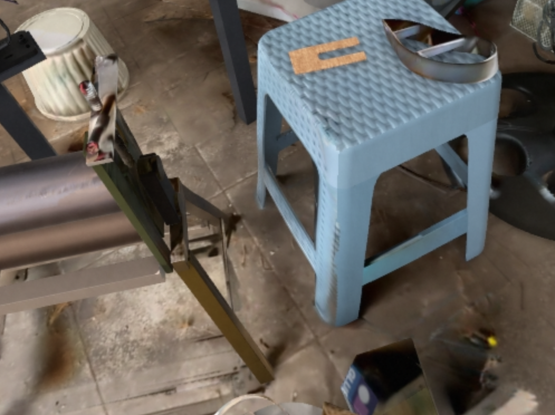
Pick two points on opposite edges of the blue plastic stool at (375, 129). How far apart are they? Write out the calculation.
True size ≈ 46.5 cm
Opposite edges: (314, 12), (437, 247)
Apparent size = √((437 - 314)² + (247 - 12)²) = 265 px
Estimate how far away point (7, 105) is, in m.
0.848
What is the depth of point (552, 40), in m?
1.052
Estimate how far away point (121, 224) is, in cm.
66.5
